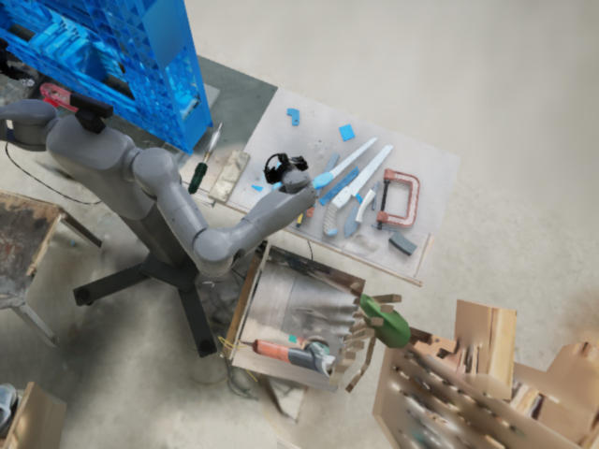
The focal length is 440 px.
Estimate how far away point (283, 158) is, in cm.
132.2
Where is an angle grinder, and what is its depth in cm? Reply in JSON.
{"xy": [308, 357], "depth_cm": 172.6}
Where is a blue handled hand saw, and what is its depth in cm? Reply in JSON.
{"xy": [328, 176], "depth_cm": 167.6}
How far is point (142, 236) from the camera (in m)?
1.785
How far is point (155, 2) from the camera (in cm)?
108.7
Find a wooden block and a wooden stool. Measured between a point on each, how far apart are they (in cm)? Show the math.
Wooden block: at (232, 174), depth ≈ 168.0 cm
Wooden stool: at (20, 218), depth ≈ 193.3 cm
Difference in the image plane ≈ 99.1 cm
Depth difference = 193.3 − 168.0 = 25.3 cm
Straight-line distance = √(difference in the image plane² + depth difference²) = √(99.1² + 25.3²) = 102.3 cm
